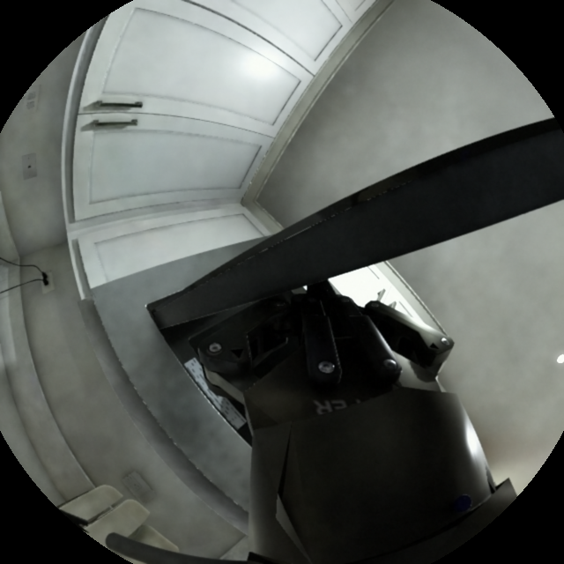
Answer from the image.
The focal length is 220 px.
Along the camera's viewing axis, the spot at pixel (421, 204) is 7.0 centimetres out.
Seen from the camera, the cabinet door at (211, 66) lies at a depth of 44.8 centimetres.
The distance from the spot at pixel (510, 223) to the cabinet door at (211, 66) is 149.0 centimetres.
